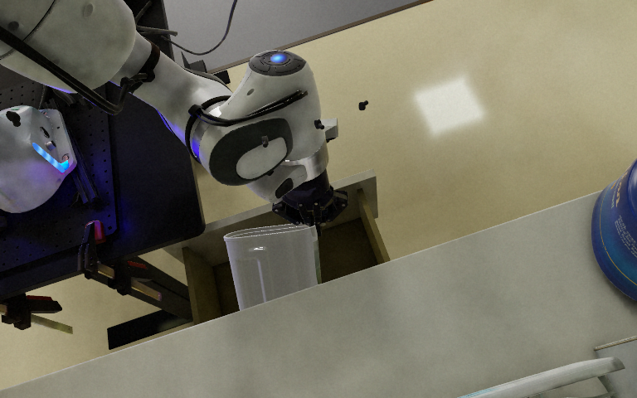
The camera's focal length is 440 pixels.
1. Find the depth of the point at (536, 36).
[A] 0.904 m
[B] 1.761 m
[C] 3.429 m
B
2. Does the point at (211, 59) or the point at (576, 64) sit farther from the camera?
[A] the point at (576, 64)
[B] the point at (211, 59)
B
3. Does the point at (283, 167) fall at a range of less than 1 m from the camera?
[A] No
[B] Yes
B
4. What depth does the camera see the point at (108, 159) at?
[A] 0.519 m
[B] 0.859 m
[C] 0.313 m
B
